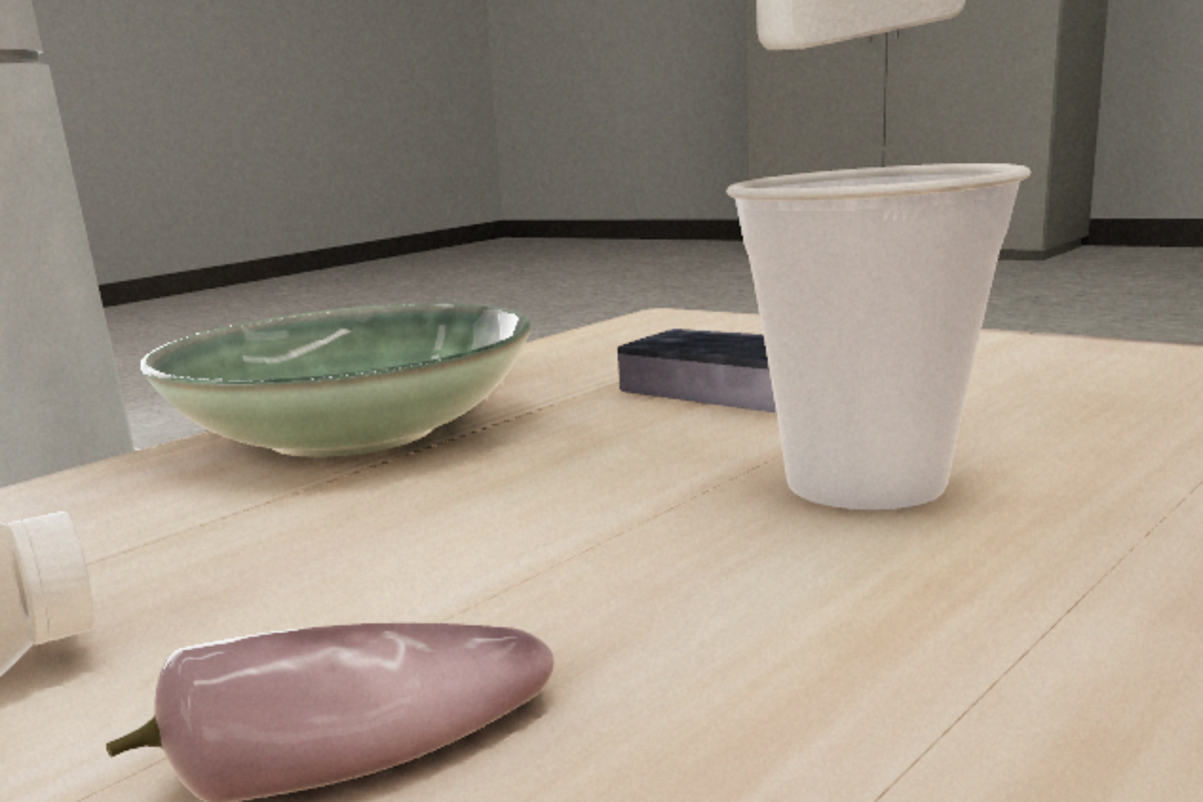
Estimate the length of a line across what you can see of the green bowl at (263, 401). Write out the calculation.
Physical size ≈ 16.9 cm
Edges: (163, 398), (512, 366)
Size in the image = √((512 − 163)² + (398 − 366)²) = 350 px
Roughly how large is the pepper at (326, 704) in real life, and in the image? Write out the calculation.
Physical size ≈ 11.1 cm
Edges: (112, 740), (554, 666)
Size in the image = √((554 − 112)² + (740 − 666)²) = 448 px
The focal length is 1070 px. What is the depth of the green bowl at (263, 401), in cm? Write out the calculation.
Depth = focal length × physical size ÷ size in the image = 1070 × 16.9 ÷ 350 = 51.7 cm
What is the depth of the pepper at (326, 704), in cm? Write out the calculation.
Depth = focal length × physical size ÷ size in the image = 1070 × 11.1 ÷ 448 = 26.5 cm
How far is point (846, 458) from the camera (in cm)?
40.5
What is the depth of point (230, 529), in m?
0.451
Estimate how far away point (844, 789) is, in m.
0.246
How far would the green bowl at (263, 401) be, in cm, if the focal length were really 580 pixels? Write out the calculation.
Depth = focal length × physical size ÷ size in the image = 580 × 16.9 ÷ 350 = 28.0 cm
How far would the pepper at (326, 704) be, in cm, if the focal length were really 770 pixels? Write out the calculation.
Depth = focal length × physical size ÷ size in the image = 770 × 11.1 ÷ 448 = 19.1 cm
